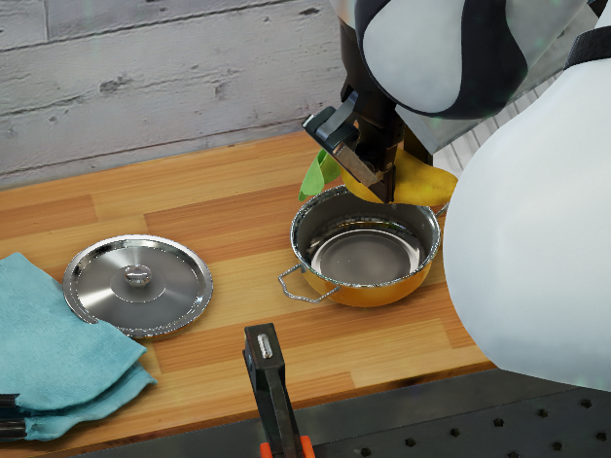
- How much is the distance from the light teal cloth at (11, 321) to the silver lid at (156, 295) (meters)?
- About 0.10 m.
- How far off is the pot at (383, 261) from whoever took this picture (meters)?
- About 1.86 m.
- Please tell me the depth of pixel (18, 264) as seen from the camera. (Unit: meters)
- About 1.86 m.
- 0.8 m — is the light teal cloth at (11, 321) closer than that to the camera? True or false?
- False.
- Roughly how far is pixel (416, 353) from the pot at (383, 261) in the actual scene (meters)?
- About 0.09 m.
